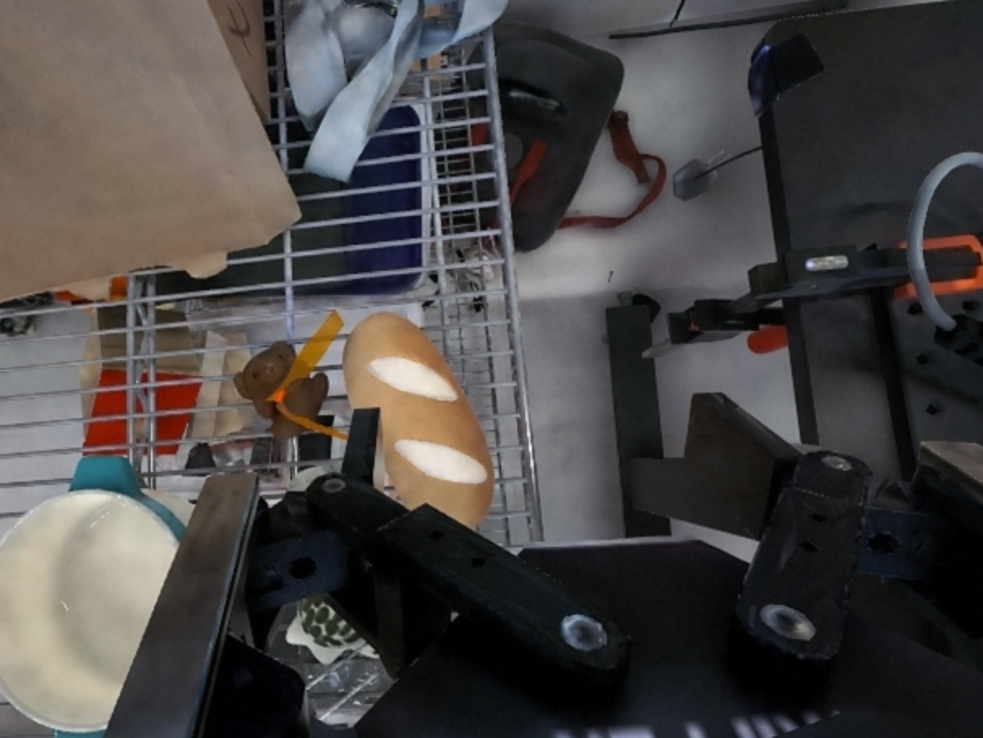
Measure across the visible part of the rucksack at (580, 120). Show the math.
Physical span ≈ 34.1 cm
Endpoints: (573, 39), (591, 226)
Span in pixels = √((591 - 573)² + (226 - 39)²) = 188 px
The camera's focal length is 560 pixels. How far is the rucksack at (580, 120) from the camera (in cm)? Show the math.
Distance = focal length × physical span / span in pixels = 560 × 34.1 / 188 = 101.6 cm
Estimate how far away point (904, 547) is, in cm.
10.9
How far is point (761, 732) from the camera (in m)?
0.064
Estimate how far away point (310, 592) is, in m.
0.113
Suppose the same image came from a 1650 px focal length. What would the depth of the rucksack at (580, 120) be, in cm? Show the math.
Distance = focal length × physical span / span in pixels = 1650 × 34.1 / 188 = 299.3 cm
